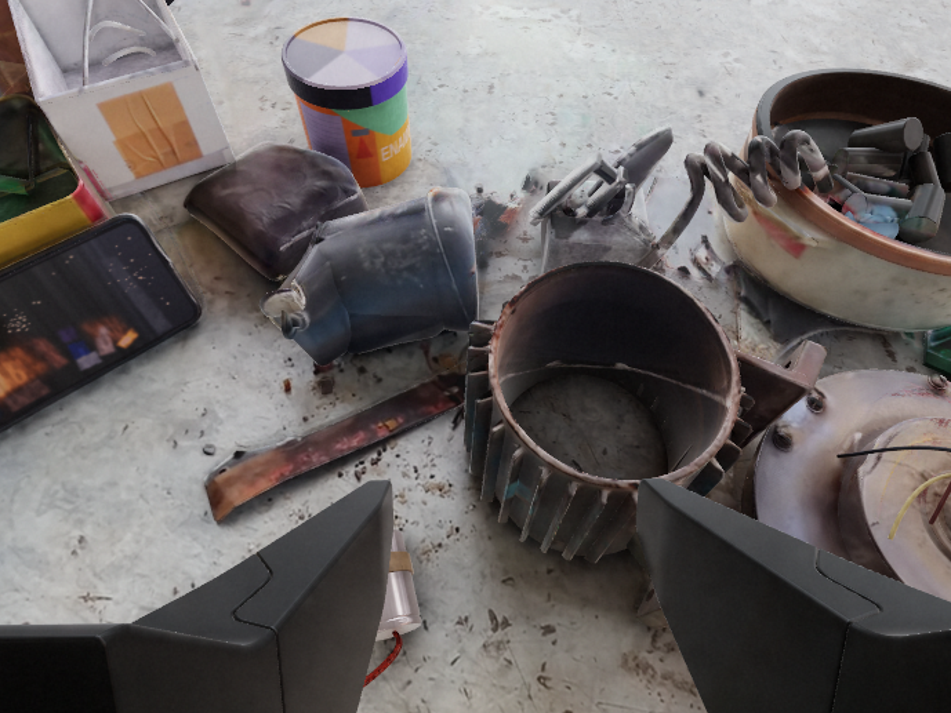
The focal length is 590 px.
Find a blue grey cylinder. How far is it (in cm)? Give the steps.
Pixel: (394, 276)
Edge pixels: (259, 306), (474, 253)
Apparent size = sqrt((474 - 259)**2 + (306 - 253)**2) = 221 px
Real size ~ 12.8 cm
Depth = focal length * real size / apparent size = 590 * 12.8 / 221 = 34.2 cm
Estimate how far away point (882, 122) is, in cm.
47.9
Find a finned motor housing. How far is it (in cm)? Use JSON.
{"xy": [699, 393], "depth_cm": 31.4}
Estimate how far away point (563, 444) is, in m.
0.368
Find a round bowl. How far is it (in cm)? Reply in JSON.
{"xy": [922, 232], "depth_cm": 38.8}
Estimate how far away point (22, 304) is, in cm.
34.7
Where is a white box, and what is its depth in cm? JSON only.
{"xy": [83, 8], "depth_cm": 46.9}
